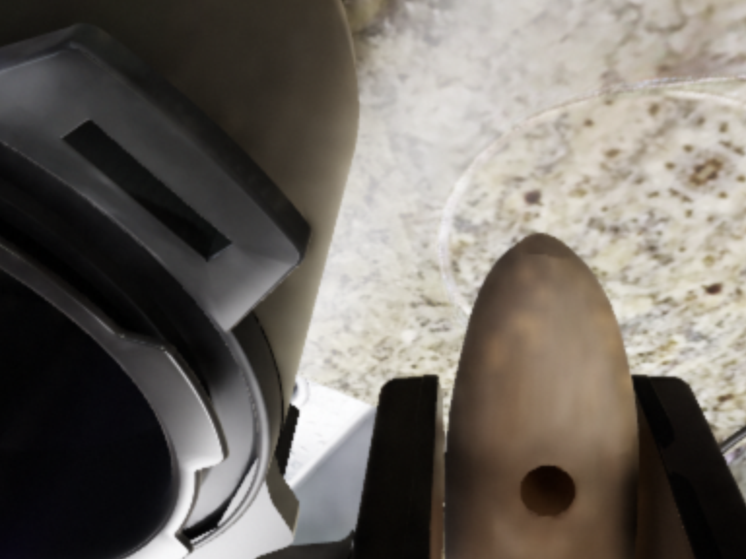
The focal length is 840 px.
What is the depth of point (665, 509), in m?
0.09
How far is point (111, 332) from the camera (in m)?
0.18
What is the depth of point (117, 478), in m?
0.29
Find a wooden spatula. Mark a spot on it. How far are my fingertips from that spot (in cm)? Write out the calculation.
Where the fingertips would meet: at (532, 439), depth: about 10.9 cm
Wooden spatula: at (515, 523), depth: about 8.8 cm
Ahead = object depth - fingertip depth = 8.8 - 10.9 = -2.1 cm
Right of the fingertips: about -0.3 cm
Down from the fingertips: about 0.3 cm
Total distance = sqrt(ahead^2 + right^2 + down^2) = sqrt((-2.1)^2 + (-0.3)^2 + 0.3^2) = 2.1 cm
